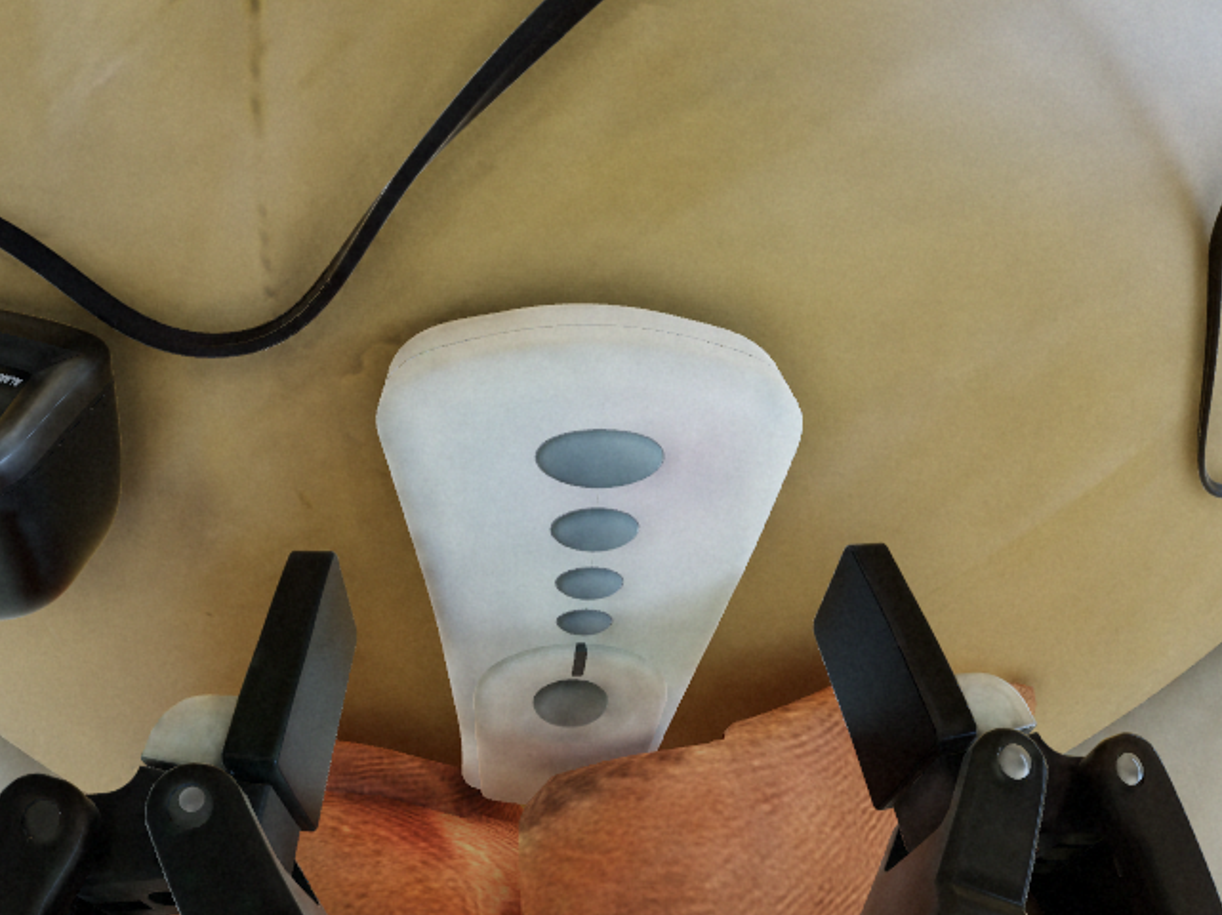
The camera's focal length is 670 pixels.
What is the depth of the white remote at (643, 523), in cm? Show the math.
True size ≈ 5.4 cm
Endpoints: (425, 578), (779, 490)
Size in the image = √((779 - 425)² + (578 - 490)²) = 365 px
Depth = focal length · true size / size in the image = 670 · 5.4 / 365 = 9.9 cm
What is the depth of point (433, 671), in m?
0.16
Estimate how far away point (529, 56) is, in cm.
6.7
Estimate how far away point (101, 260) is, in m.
0.10
